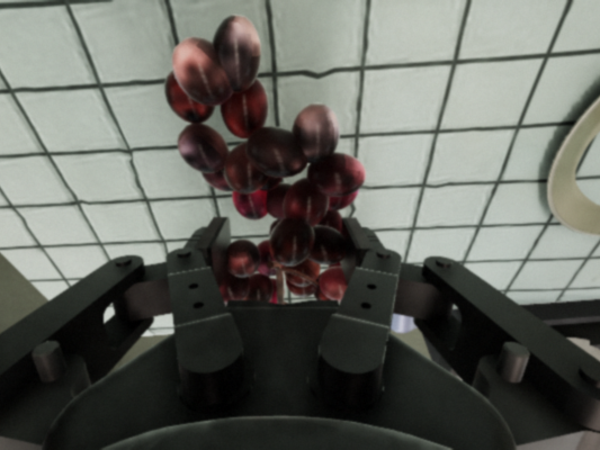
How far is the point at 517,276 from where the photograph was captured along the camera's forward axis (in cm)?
27.7

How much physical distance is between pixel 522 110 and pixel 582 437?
178mm

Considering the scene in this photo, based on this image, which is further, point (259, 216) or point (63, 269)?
point (63, 269)

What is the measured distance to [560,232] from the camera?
24.6 centimetres

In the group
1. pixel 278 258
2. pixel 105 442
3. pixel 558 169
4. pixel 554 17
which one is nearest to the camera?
pixel 105 442

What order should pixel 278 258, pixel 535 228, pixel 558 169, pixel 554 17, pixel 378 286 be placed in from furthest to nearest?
pixel 535 228, pixel 558 169, pixel 554 17, pixel 278 258, pixel 378 286

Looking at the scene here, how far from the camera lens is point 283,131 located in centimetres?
10.9

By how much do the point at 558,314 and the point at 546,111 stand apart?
237mm

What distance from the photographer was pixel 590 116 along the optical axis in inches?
7.21

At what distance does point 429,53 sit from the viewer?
169 millimetres

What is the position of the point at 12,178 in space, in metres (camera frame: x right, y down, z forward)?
(-0.189, -0.031, 0.207)

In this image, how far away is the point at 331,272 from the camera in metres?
0.161

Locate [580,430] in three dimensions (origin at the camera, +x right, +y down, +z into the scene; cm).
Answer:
(5.3, 3.9, 6.4)

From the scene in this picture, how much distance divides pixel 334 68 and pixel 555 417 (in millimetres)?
164

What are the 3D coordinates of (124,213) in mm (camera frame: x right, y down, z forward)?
(-126, -8, 227)

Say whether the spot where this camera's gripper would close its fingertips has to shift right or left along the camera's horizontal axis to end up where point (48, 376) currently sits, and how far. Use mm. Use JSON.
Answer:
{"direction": "left", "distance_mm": 48}

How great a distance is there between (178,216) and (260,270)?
0.099 meters

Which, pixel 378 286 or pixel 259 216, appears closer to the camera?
pixel 378 286

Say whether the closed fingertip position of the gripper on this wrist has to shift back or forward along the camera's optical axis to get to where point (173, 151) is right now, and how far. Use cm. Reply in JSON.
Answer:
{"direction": "forward", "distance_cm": 4.3}

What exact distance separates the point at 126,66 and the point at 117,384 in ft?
0.543

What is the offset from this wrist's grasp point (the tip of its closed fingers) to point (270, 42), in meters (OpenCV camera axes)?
(-0.008, -0.099, 0.008)

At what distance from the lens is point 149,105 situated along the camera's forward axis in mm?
181

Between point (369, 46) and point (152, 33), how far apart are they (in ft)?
0.358

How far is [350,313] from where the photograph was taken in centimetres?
7.5

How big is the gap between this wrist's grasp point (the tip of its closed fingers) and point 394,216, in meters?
0.111

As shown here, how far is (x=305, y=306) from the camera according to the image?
8.9 cm

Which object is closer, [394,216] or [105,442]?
[105,442]
